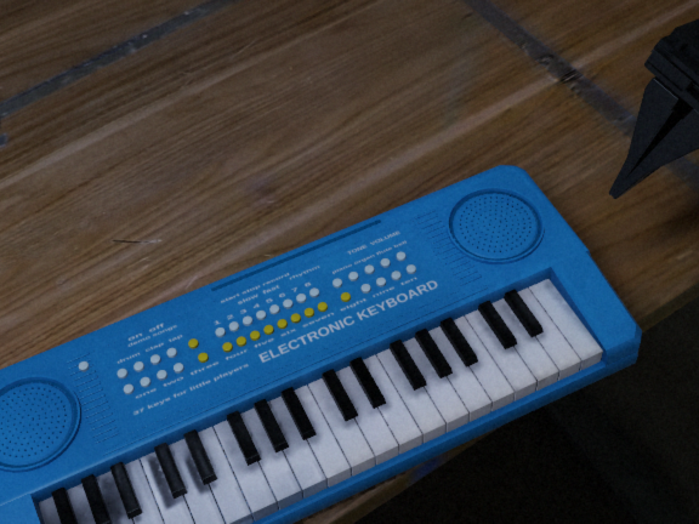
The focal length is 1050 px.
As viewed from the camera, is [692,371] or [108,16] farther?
[692,371]

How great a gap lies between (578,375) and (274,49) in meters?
0.411

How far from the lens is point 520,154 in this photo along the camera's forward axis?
827 millimetres

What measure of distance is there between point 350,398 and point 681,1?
498 mm

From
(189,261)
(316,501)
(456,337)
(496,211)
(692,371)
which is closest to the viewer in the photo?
(316,501)

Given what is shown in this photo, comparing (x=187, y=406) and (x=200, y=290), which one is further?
(x=200, y=290)

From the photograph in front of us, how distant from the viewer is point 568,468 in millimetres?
1603

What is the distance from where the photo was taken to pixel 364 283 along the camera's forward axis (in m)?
0.706

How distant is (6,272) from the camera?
2.583 ft

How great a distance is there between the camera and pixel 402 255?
2.345 ft

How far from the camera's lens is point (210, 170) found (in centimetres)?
83.7

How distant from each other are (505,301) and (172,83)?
36.9cm

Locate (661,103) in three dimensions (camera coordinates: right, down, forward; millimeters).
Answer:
(186, -94, 625)

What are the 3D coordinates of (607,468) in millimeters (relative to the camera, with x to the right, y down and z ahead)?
(383, 307, 1562)

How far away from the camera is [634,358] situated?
2.282 ft

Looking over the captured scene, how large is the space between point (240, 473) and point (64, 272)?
239mm

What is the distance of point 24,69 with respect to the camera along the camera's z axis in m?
0.923

